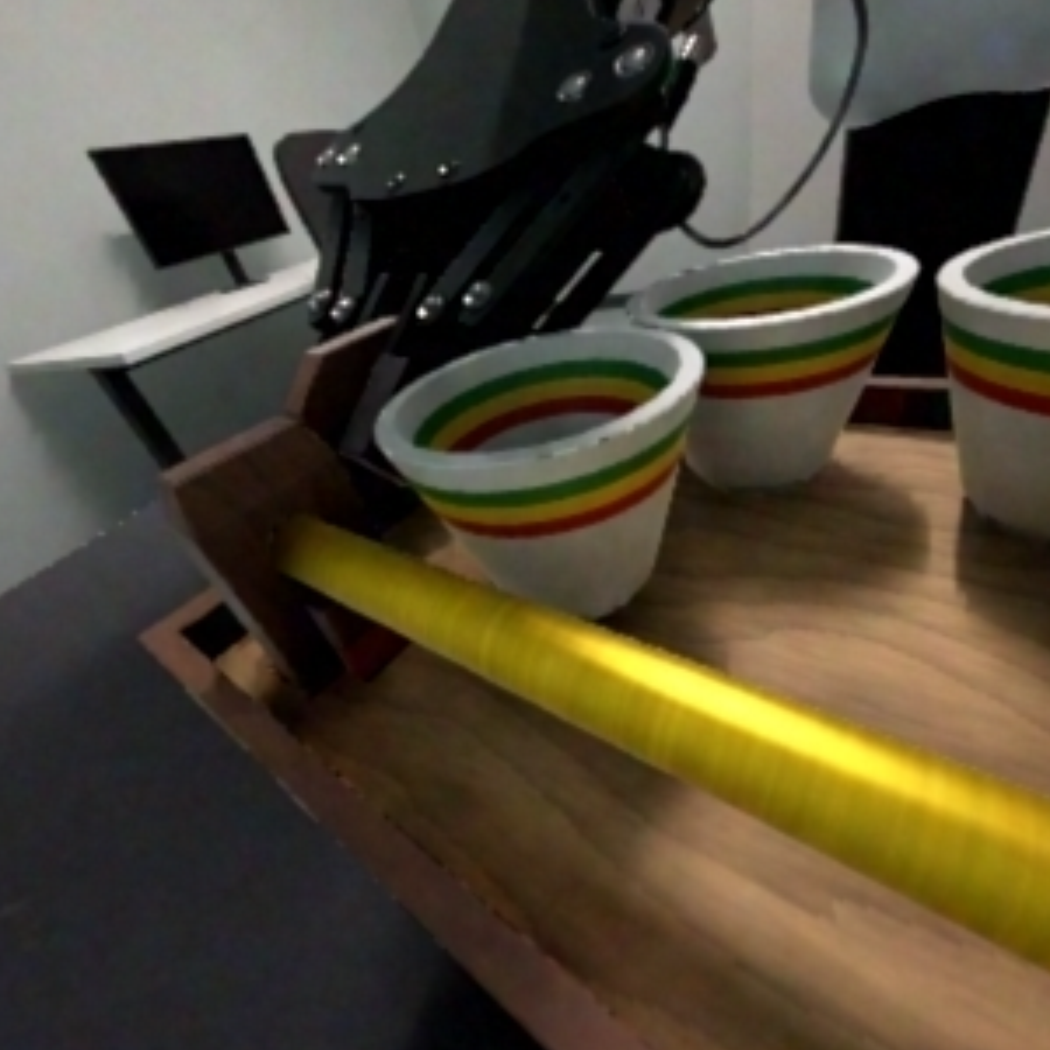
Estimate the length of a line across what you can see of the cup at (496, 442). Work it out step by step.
True span ~ 3.6 cm
Opposite edges: (381, 414), (671, 486)
Span in the image = sqrt((671 - 381)**2 + (486 - 414)**2) = 299 px
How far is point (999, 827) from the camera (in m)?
0.03
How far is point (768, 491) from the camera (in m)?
0.09
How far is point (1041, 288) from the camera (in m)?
0.07
